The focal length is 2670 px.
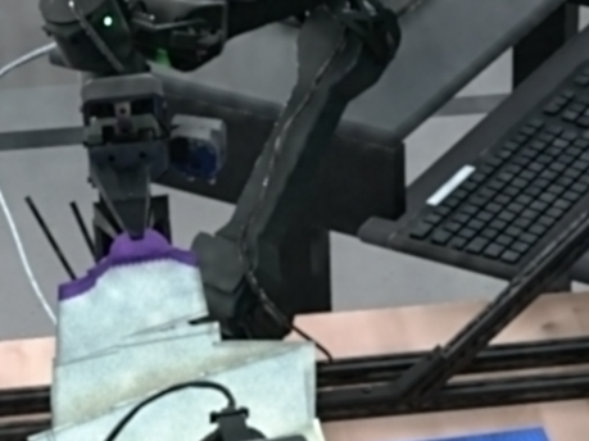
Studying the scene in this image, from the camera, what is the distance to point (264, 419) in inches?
81.49

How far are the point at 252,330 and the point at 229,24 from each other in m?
0.281

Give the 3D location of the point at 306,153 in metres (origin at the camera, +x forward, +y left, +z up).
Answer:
(2.341, -0.010, 0.059)

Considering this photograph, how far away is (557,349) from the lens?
8.035 ft

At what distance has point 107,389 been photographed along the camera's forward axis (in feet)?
6.742

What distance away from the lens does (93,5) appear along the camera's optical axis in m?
2.062

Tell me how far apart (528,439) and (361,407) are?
21.9 centimetres

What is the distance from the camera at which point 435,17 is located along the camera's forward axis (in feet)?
9.369

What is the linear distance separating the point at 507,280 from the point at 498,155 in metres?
0.221

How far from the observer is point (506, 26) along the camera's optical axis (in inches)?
111.46

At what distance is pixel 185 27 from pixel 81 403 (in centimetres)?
31.5

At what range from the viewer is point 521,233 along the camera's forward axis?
2612mm

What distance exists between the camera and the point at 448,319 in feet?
8.321

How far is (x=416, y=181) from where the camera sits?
2.750 metres

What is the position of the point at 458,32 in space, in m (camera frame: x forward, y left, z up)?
(2.821, -0.173, 0.198)

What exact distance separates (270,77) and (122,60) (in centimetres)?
65.2

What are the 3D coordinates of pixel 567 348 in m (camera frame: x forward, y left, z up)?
(2.450, -0.250, -0.117)

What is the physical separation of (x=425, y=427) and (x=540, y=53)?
95.4 cm
